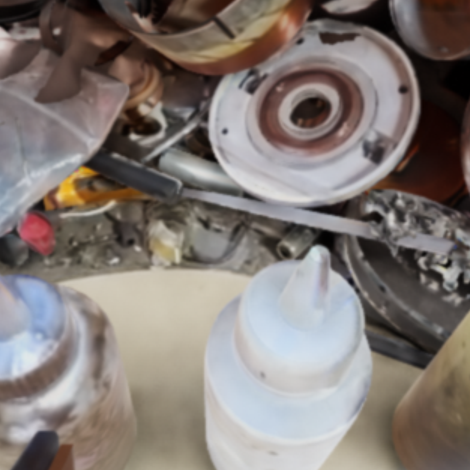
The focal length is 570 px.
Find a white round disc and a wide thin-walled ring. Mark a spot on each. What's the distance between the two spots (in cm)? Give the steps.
White round disc: at (370, 149), depth ≈ 27.2 cm
Wide thin-walled ring: at (257, 26), depth ≈ 27.6 cm
Gap in the image plane ≈ 8.0 cm
Depth gap = 27.6 - 27.2 = 0.4 cm
Distance = √(gap in the image plane² + depth gap²) = √(8.0² + 0.4²) = 8.0 cm
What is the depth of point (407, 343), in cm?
25.9
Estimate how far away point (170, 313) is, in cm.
26.2
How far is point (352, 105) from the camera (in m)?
0.28
